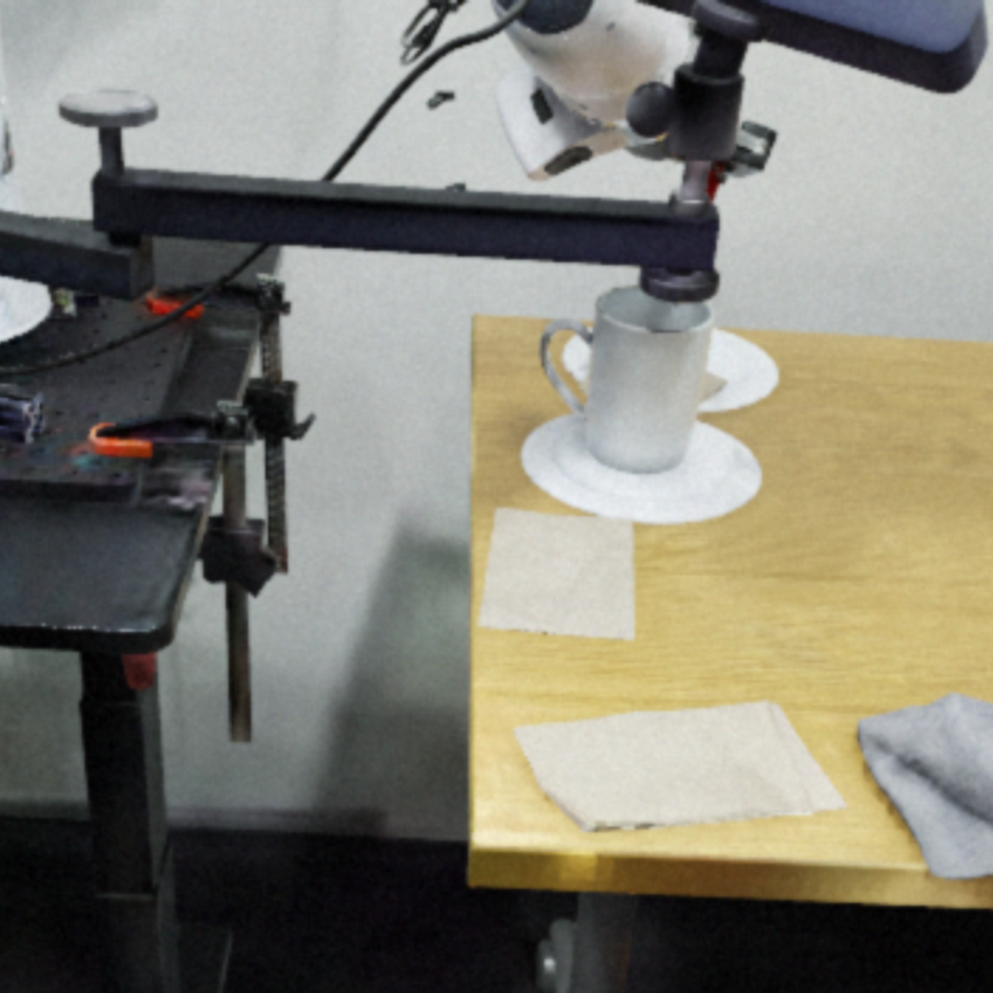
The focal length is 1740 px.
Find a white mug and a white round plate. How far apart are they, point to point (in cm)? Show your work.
White mug: at (630, 407), depth: about 129.9 cm
White round plate: at (715, 492), depth: about 133.6 cm
Difference across the image: about 9.0 cm
Depth difference = 133.6 - 129.9 = 3.7 cm
Distance = sqrt(difference across the image^2 + depth difference^2) = sqrt(9.0^2 + 3.7^2) = 9.7 cm
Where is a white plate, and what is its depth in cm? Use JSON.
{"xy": [757, 373], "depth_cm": 152.0}
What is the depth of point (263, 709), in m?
2.068
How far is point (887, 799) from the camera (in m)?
1.040
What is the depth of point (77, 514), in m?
1.040
